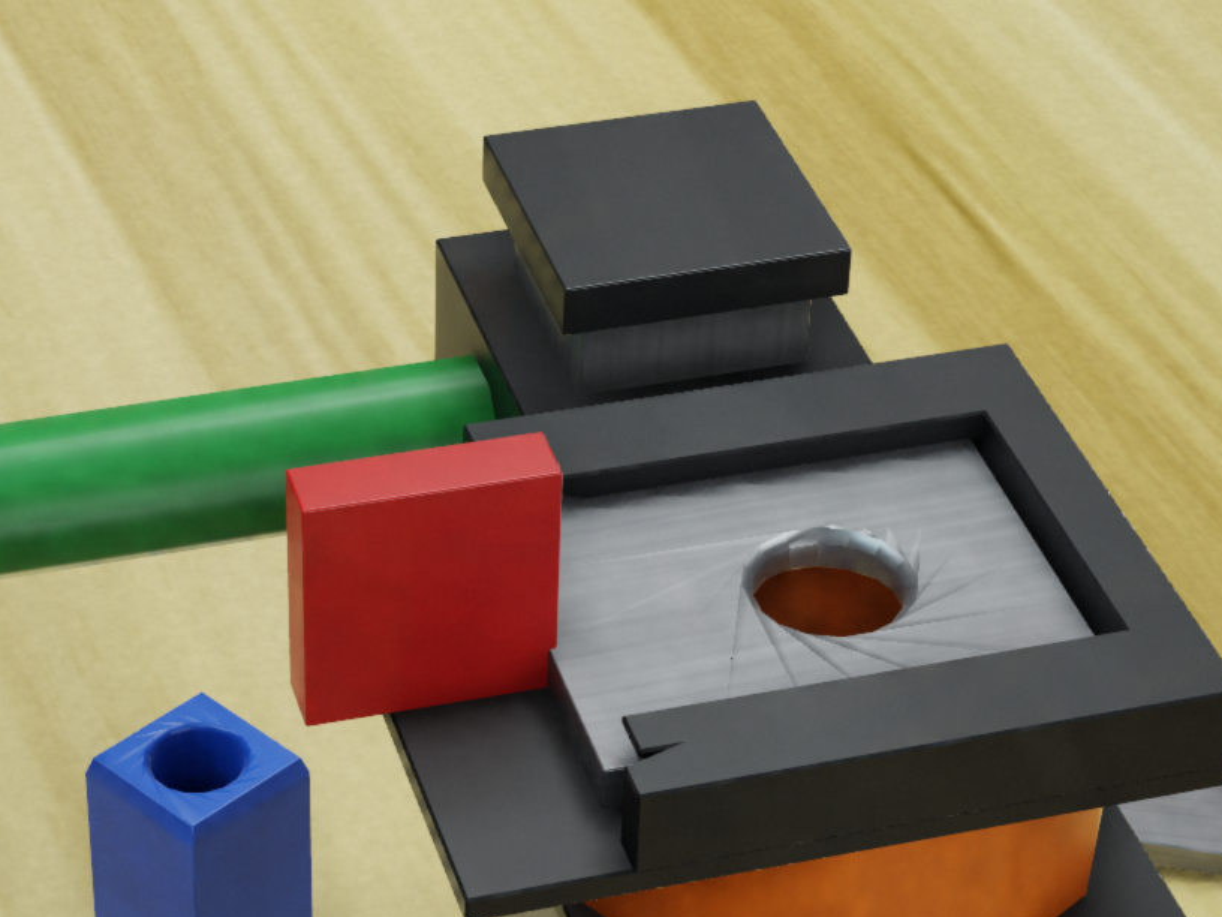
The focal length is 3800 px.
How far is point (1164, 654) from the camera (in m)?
0.362
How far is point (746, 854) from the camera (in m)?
0.352
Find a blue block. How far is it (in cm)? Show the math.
Position in the image: (189, 889)
Edge pixels: (93, 883), (311, 869)
Apparent size = √((311 - 93)² + (883 - 869)²) = 218 px
True size ≈ 3.3 cm
Distance = focal length · true size / apparent size = 3800 · 3.3 / 218 = 57.5 cm
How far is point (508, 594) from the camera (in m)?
0.361
